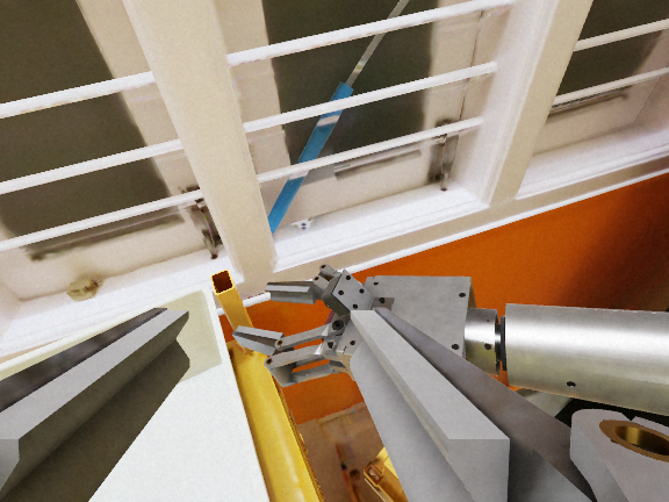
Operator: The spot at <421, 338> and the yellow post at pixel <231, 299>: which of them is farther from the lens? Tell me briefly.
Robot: Probably the yellow post at pixel <231, 299>.
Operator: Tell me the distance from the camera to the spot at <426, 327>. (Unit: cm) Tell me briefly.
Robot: Looks like 21.2 cm.
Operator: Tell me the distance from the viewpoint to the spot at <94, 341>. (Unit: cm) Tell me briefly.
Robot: It's roughly 5.9 cm from the lens.
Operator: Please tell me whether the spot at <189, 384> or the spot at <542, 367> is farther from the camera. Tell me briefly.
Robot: The spot at <189, 384> is farther.
